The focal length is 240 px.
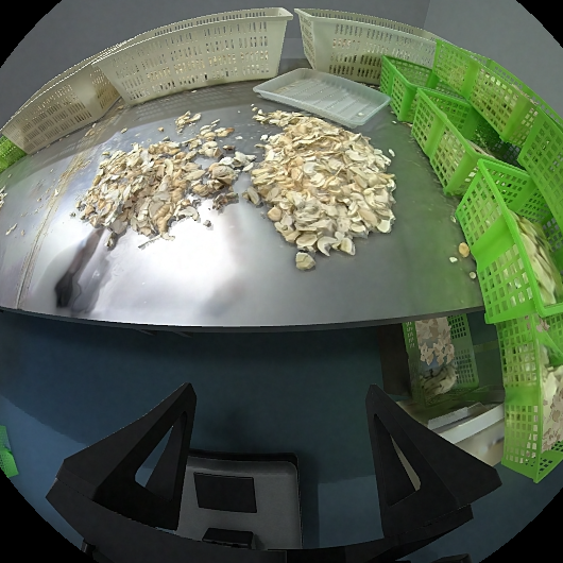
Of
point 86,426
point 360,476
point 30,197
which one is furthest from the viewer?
point 86,426

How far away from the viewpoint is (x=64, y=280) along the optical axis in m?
0.277

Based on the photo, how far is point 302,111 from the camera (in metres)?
0.406

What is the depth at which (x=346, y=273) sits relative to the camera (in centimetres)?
27.2

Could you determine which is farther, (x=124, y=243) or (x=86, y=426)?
(x=86, y=426)

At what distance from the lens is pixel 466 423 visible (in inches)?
10.72

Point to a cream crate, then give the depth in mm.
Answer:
(83, 88), 345 mm

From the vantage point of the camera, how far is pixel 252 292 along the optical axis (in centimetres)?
26.7

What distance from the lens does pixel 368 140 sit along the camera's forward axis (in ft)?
1.204

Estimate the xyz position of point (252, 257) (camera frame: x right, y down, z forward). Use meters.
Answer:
(-0.034, -0.028, 0.282)

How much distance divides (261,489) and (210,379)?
47.1 centimetres

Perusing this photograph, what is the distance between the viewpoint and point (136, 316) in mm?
257

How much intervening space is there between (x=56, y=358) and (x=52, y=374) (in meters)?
0.105

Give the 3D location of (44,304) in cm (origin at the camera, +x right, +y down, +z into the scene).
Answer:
(-39.2, 4.5, 26.2)

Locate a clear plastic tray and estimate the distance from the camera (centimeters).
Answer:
[322, 90], 44.4 centimeters

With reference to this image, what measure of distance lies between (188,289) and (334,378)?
78.9cm

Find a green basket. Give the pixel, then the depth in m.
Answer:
(470,123), 0.325 m

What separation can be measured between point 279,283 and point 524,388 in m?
0.444

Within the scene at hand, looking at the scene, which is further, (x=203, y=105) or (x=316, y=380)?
(x=316, y=380)

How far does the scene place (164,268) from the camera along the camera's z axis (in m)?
0.280
